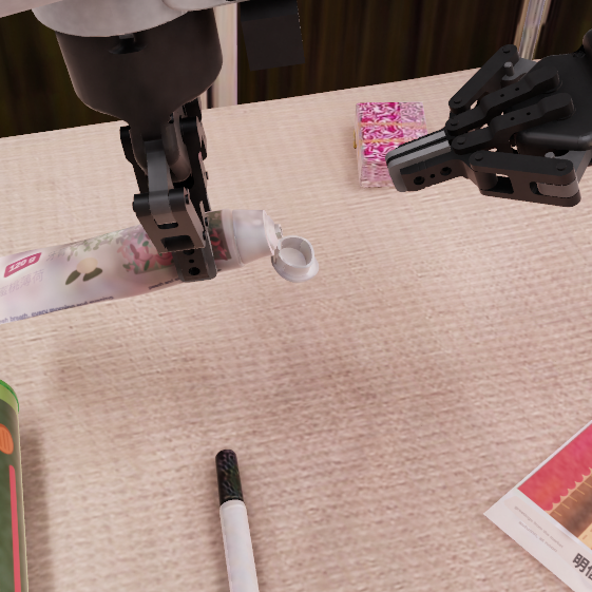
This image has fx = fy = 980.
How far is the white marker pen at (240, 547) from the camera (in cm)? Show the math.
Real size ≈ 1.5 cm
Endpoints: (224, 550), (252, 546)
Size in pixels = sqrt((252 - 224)^2 + (550 - 546)^2) = 28 px
Depth = focal length * real size / size in pixels = 980 * 1.5 / 28 = 52.5 cm
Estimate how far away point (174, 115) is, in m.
0.477
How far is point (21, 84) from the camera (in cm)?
102.3
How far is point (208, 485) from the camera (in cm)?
59.2
